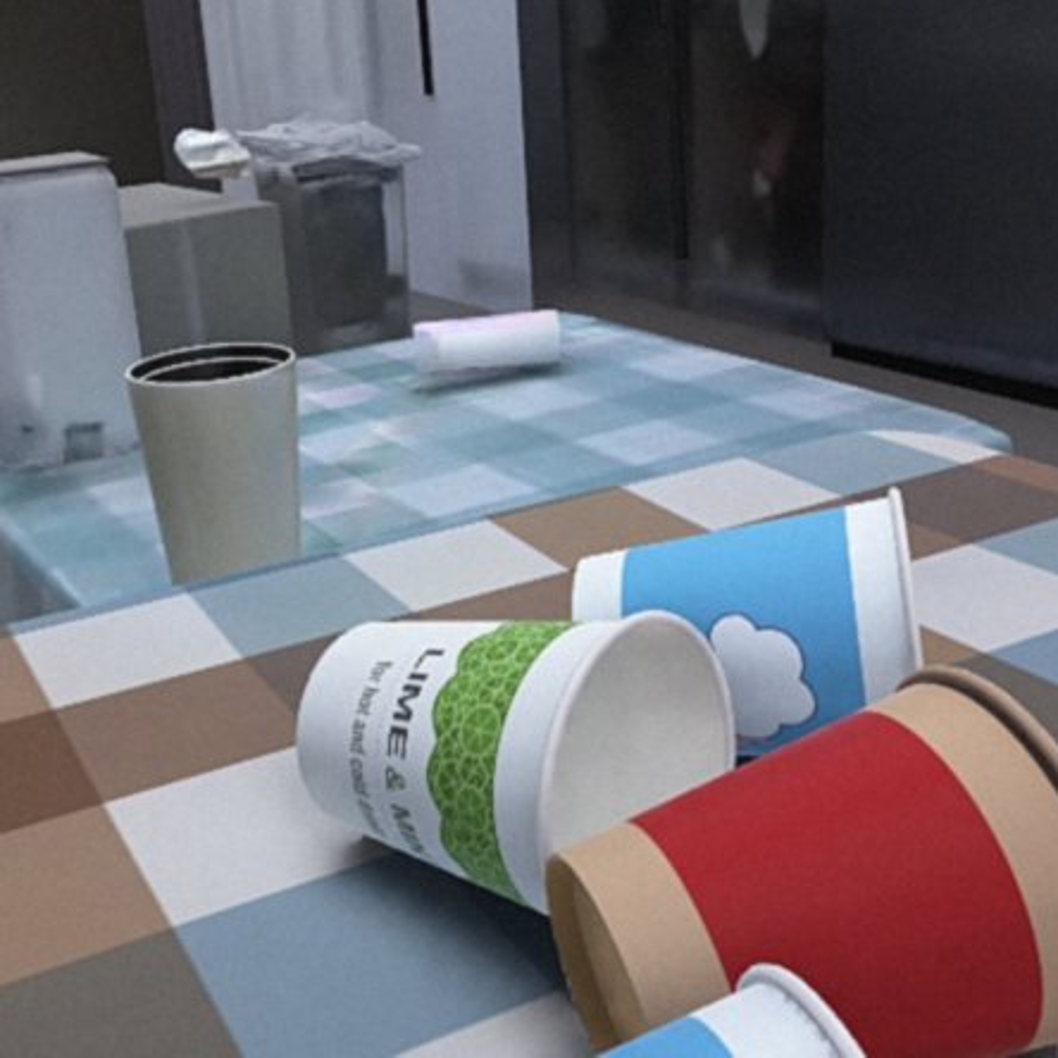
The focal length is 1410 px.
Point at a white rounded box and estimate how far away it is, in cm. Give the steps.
Location: (60, 251)
Endpoints: (19, 160), (61, 457)
Apparent span = sqrt((61 - 19)^2 + (457 - 160)^2) = 300 px
Real span: about 20.2 cm
Depth = focal length * real span / apparent span = 1410 * 20.2 / 300 = 94.9 cm
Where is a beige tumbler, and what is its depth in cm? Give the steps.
Location: (215, 503)
Endpoints: (148, 474), (297, 441)
Apparent span = sqrt((297 - 148)^2 + (474 - 441)^2) = 153 px
Real span: about 7.1 cm
Depth = focal length * real span / apparent span = 1410 * 7.1 / 153 = 65.4 cm
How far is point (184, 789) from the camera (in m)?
0.381
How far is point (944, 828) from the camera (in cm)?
23.4
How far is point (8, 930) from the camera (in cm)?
32.7
